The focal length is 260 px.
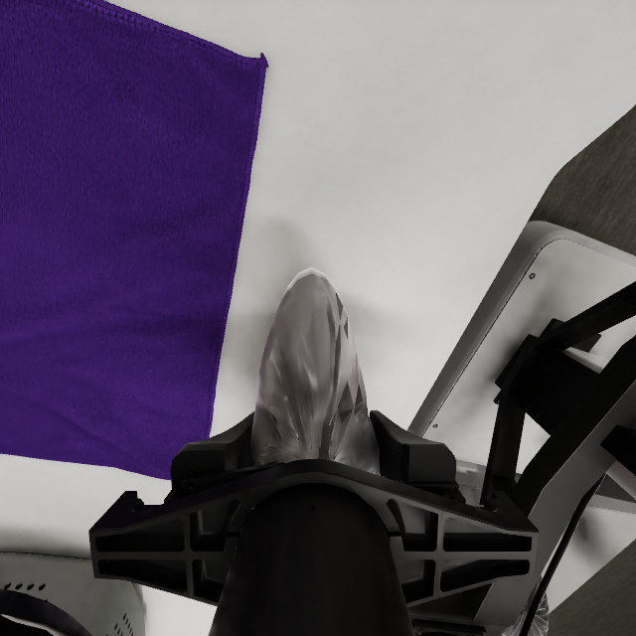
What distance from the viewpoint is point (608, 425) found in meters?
0.285

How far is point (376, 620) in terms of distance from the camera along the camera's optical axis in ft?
0.197

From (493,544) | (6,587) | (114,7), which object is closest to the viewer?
(493,544)

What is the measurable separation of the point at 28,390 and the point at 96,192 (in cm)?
17.2

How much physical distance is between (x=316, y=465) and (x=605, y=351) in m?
0.590

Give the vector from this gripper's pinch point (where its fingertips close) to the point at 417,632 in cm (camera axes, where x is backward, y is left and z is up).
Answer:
(-11.0, -11.5, -27.9)

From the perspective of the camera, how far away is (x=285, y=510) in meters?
0.086

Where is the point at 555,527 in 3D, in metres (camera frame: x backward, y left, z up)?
(-0.324, -0.290, -0.256)

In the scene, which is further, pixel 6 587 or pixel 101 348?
pixel 6 587

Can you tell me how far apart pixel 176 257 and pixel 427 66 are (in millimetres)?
188

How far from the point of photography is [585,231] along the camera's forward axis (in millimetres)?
924

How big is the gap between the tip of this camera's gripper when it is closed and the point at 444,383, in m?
0.368

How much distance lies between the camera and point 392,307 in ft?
0.660

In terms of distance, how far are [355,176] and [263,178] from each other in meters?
0.057

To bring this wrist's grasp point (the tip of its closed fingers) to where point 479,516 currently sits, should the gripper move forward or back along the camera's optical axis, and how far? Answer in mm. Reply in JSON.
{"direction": "back", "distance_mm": 91}

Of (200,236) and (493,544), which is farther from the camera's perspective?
(200,236)

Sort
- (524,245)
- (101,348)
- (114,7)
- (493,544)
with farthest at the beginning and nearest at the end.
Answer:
(524,245) → (101,348) → (114,7) → (493,544)

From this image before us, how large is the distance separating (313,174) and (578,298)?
46.7cm

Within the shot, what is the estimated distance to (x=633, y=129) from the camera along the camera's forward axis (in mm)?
812

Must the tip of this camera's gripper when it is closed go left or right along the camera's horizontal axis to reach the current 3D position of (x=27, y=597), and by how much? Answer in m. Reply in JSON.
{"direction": "left", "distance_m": 0.043}

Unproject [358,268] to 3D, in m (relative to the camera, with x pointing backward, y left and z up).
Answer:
(-0.189, -0.029, 0.035)

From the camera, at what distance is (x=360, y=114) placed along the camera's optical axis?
154 mm

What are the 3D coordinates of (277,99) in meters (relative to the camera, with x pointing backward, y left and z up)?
(-0.150, 0.023, 0.124)

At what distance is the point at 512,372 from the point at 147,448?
0.486m

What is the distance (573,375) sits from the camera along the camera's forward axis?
1.126ft

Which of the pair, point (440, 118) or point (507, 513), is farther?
point (440, 118)

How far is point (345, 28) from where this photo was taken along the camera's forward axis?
0.140 m
